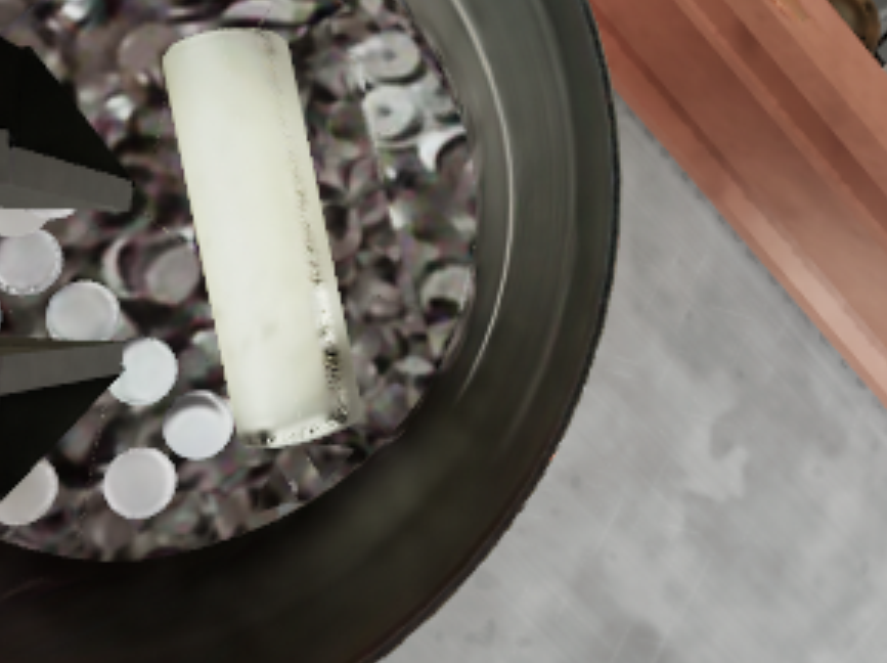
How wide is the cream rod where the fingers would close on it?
33 mm or so.

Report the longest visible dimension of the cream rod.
It comes to about 106 mm.

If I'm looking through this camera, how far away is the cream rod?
Close to 201 mm.

